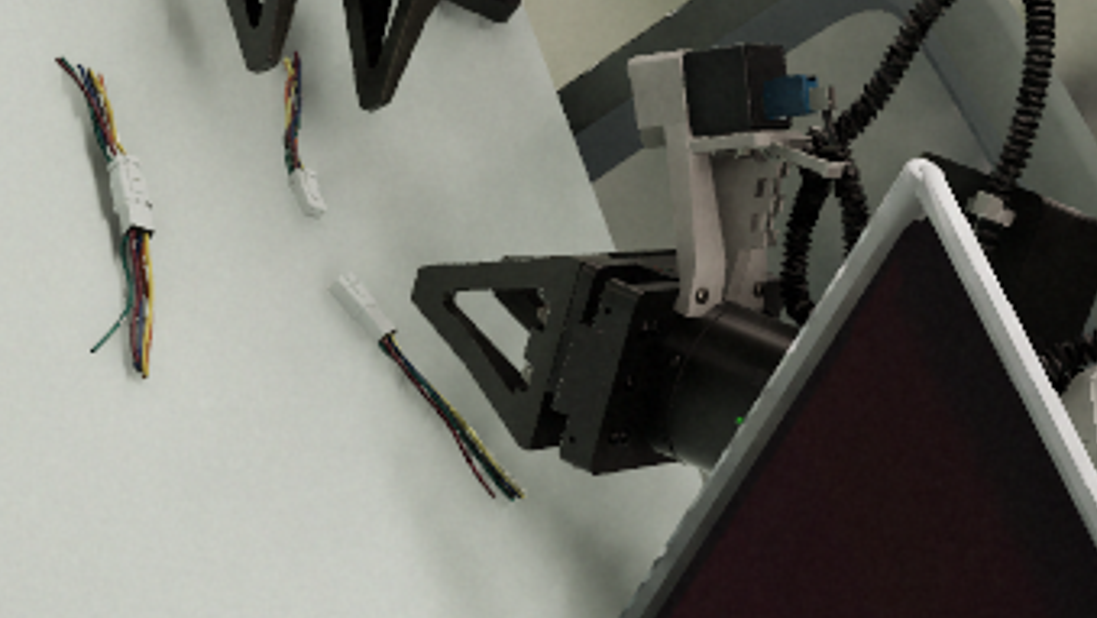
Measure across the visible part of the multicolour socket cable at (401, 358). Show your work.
Actual size ≈ 10.1 cm
Edge pixels: (338, 278), (514, 500)
Apparent size = √((514 − 338)² + (500 − 278)²) = 283 px
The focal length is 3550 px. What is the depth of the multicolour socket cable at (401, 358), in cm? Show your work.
Distance from the camera = focal length × actual size / apparent size = 3550 × 10.1 / 283 = 126.7 cm
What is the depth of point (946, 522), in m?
0.615
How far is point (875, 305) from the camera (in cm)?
64.2
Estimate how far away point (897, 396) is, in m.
0.632
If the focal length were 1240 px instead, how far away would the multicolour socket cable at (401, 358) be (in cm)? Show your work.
Distance from the camera = focal length × actual size / apparent size = 1240 × 10.1 / 283 = 44.3 cm
